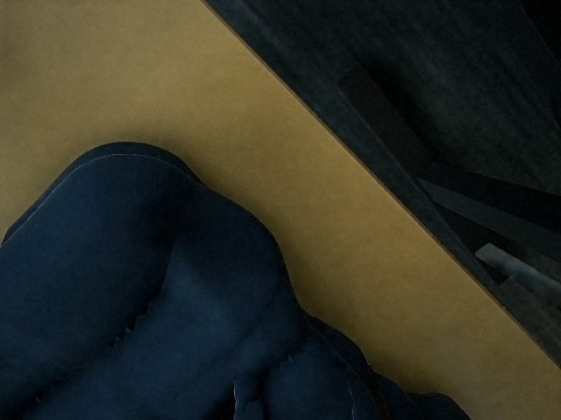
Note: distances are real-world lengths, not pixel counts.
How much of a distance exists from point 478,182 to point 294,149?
23.95 inches

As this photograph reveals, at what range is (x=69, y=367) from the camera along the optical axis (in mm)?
126

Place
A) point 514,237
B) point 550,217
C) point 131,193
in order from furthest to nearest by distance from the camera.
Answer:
point 514,237
point 550,217
point 131,193

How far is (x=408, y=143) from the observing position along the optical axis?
864 millimetres

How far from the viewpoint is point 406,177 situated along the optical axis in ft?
3.01

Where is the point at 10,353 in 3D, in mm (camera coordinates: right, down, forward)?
(-80, 43, 118)

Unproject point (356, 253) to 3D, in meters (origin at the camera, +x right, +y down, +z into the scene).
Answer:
(0.031, 0.018, 0.160)

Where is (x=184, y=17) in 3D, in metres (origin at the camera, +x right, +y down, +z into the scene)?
(-0.033, -0.067, 0.138)

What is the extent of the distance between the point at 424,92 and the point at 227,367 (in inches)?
34.78

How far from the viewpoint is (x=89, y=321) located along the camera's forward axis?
0.12 metres

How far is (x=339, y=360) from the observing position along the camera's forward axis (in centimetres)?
11.9

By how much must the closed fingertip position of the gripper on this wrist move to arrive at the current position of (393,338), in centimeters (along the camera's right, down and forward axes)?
(4.1, -1.2, 1.8)

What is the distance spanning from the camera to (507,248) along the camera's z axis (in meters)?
0.96

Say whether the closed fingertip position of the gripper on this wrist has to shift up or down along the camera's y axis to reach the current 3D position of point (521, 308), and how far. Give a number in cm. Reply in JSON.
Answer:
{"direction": "down", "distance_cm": 18.3}

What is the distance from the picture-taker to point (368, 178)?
0.503 ft

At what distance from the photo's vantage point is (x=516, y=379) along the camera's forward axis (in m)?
0.18

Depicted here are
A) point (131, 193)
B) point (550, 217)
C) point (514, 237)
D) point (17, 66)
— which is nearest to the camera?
point (131, 193)

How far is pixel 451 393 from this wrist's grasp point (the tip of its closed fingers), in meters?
0.07

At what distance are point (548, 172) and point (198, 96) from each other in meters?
1.02

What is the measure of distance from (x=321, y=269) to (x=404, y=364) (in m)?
0.06

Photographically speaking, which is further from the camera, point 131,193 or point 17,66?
point 17,66

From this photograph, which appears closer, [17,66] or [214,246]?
[214,246]

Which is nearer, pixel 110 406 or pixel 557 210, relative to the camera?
pixel 110 406

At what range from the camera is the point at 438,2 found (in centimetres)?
83.3

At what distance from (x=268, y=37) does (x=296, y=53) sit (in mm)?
68

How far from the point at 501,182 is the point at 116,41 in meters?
0.62

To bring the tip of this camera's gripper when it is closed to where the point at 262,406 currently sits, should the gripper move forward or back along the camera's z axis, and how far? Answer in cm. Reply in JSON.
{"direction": "back", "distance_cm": 3.9}
